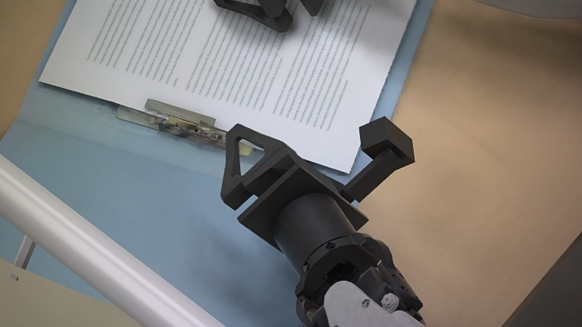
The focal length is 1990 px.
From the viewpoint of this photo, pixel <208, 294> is 1.7 metres away.
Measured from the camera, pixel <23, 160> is 1.8 metres away.
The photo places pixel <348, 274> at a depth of 1.5 metres.
